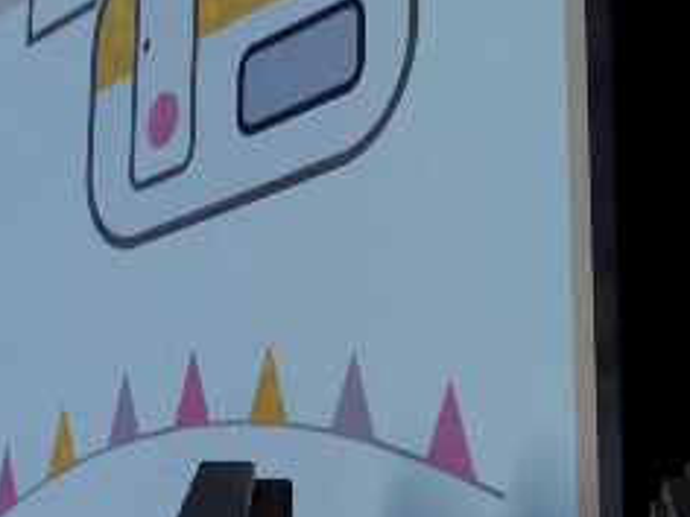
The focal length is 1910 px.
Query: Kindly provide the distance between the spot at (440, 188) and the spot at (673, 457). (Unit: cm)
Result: About 4.3 cm
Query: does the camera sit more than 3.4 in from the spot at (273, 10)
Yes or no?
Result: Yes
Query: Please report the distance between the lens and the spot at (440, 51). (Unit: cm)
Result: About 19.0 cm
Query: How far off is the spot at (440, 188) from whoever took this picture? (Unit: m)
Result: About 0.187 m
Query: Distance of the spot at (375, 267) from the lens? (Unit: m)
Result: About 0.193 m
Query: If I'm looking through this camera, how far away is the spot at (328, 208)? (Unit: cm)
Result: About 20.1 cm
